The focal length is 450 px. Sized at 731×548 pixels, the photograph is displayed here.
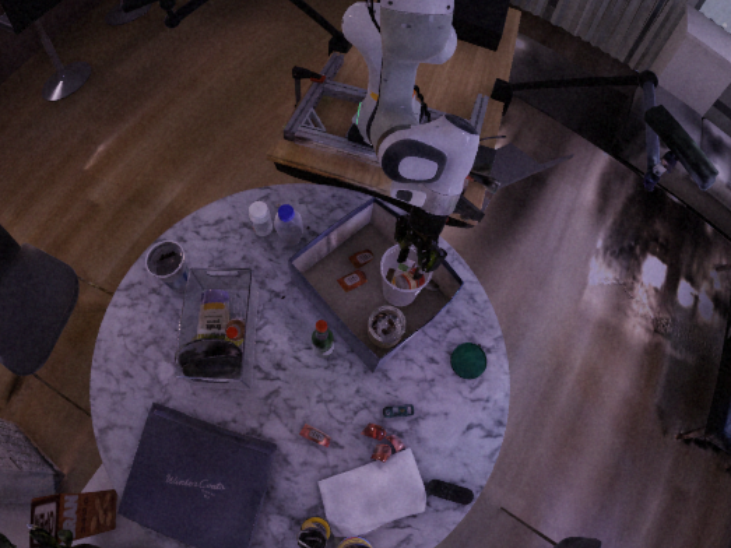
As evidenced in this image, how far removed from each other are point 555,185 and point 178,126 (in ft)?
6.869

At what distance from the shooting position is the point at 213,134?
2.252 metres

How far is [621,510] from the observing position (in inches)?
61.37

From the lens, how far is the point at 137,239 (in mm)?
1961

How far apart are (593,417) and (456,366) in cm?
112.8

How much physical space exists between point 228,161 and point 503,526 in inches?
83.01

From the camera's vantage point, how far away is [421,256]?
2.996 ft

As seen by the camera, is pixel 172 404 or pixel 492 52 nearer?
pixel 172 404

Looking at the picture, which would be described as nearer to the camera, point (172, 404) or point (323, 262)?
point (172, 404)

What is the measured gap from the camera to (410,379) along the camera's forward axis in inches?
40.40

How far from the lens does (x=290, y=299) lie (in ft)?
3.579

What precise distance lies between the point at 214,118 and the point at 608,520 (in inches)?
110.34

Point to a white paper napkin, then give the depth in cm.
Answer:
(387,495), 90.5 cm

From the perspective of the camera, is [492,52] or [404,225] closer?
[404,225]

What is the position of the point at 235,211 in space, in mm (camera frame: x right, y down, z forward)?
(-354, -171, 1188)

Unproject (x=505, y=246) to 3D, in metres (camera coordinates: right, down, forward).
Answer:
(0.664, -0.133, 2.070)

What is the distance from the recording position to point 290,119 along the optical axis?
1.231m

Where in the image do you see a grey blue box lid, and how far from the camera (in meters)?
(222,466), 0.888 meters

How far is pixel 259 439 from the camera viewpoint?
923 mm
